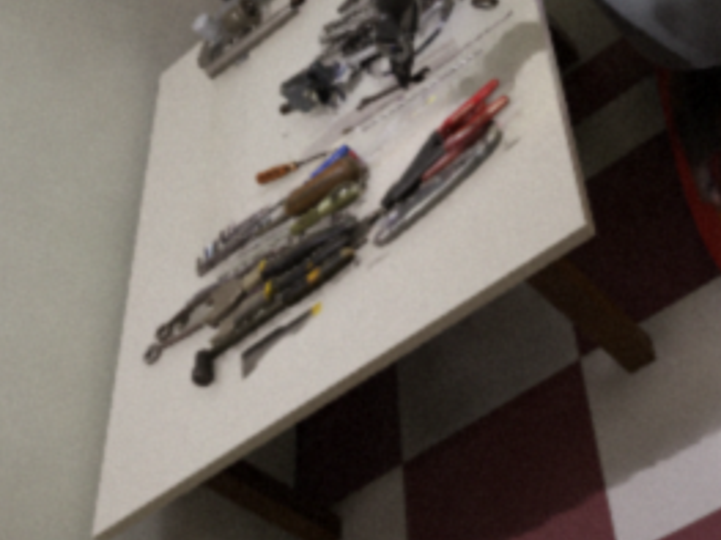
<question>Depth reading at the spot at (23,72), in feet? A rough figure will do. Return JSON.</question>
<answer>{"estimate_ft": 6}</answer>
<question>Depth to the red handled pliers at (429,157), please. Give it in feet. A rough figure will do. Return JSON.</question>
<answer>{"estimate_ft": 5}</answer>
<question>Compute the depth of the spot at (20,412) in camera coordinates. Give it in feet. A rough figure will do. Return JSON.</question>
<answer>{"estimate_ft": 5}</answer>
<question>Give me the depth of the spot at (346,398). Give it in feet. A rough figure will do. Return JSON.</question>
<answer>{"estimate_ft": 6}</answer>
